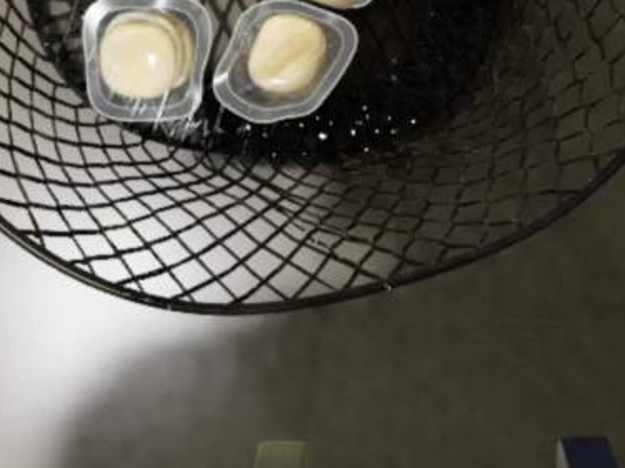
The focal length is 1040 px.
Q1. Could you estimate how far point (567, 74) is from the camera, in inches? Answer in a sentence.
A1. The camera is separated from point (567, 74) by 14.0 inches.

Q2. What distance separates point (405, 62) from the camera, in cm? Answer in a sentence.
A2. Along the camera's viewing axis, point (405, 62) is 35.0 centimetres out.

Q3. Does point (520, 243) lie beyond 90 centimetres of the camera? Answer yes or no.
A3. no

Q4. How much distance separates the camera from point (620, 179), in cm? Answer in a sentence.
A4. Seen from the camera, point (620, 179) lies at a depth of 36.3 centimetres.

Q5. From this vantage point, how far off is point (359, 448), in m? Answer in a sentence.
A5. The estimated depth of point (359, 448) from the camera is 0.369 metres.

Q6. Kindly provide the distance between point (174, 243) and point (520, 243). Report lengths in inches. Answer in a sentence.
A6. The 3D distance between point (174, 243) and point (520, 243) comes to 4.7 inches.

